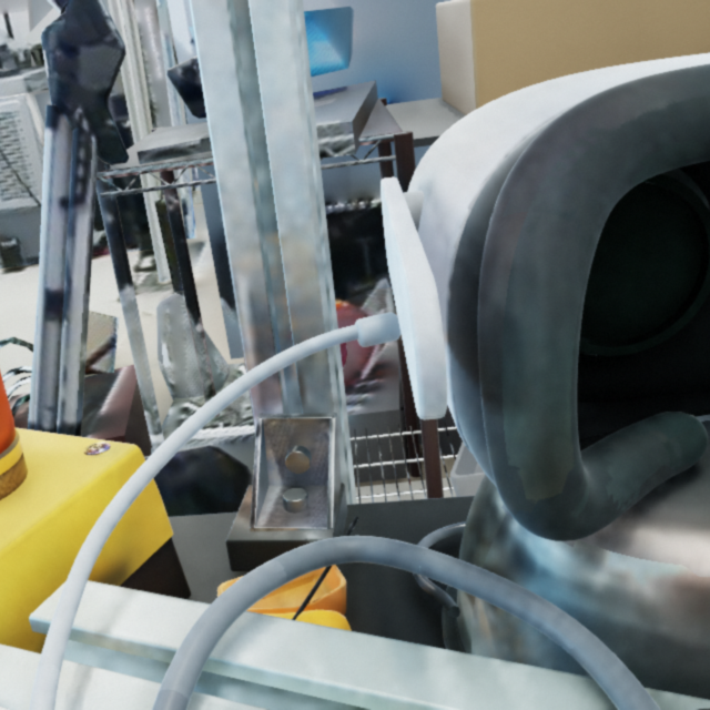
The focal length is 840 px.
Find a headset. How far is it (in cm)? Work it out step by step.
Location: (678, 203)
Edge pixels: (622, 64), (684, 470)
Apparent span = √((684 − 622)² + (470 − 64)²) = 411 px
Actual span ≈ 9.7 cm
Distance = focal length × actual span ÷ apparent span = 840 × 9.7 ÷ 411 = 19.8 cm
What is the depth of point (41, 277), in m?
1.03
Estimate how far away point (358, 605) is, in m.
0.26
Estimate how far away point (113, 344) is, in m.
1.74
